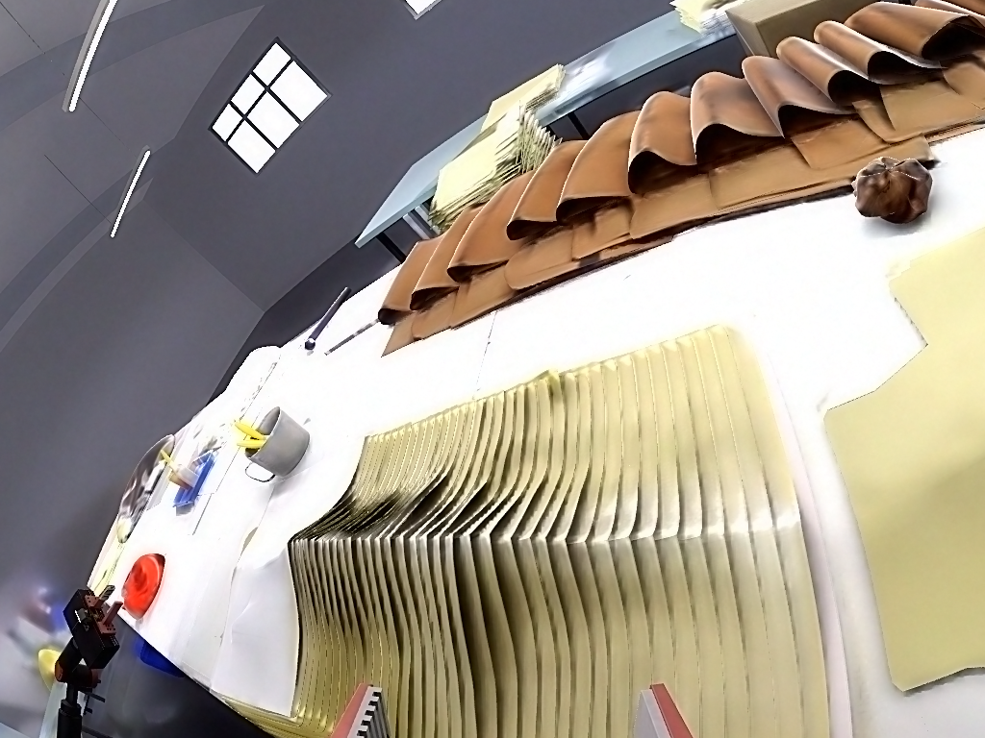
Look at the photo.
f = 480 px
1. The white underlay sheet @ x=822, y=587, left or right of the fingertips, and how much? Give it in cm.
The side offset from the fingertips to the white underlay sheet @ x=822, y=587 works out to 22.2 centimetres to the right.
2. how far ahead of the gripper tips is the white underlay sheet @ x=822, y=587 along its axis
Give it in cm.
In the pointing direction, the distance still to close between the jaws and the white underlay sheet @ x=822, y=587 is 15.7 centimetres.
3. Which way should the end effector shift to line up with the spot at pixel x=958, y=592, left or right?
In the photo, the spot at pixel x=958, y=592 is found to the right of the gripper.
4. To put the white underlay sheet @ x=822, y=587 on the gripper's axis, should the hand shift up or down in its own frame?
To aim directly at the white underlay sheet @ x=822, y=587, the end effector must shift, in its own frame, down.
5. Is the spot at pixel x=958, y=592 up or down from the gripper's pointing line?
To aim directly at the spot at pixel x=958, y=592, the end effector must shift, in its own frame, down.
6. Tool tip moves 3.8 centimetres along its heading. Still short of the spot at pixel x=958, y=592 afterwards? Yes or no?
Yes.
